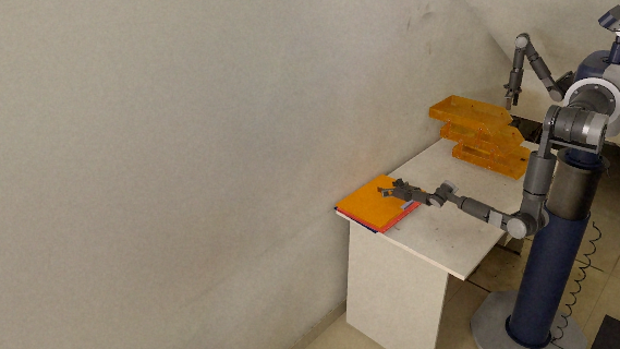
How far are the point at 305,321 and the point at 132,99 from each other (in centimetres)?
142.4

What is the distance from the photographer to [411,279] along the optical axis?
6.351 feet

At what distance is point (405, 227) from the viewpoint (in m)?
1.897

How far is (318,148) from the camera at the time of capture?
179.5cm

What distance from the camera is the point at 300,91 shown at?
1.597 meters

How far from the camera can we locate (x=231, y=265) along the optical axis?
1661mm

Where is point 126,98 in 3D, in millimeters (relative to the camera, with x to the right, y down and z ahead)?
(-449, -187, 1145)

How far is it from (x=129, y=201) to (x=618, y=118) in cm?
158.4

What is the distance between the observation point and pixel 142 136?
1.214m

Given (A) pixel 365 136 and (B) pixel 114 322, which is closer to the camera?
(B) pixel 114 322

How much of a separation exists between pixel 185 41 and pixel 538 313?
6.265ft

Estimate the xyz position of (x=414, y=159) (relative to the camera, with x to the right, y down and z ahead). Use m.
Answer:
(0.543, -0.077, 2.372)

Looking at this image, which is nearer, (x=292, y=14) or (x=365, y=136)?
(x=292, y=14)

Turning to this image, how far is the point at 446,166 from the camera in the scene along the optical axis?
2.312m

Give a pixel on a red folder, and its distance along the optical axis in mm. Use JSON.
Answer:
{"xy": [394, 221], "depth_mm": 1901}

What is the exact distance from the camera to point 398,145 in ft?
7.436

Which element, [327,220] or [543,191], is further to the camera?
[327,220]
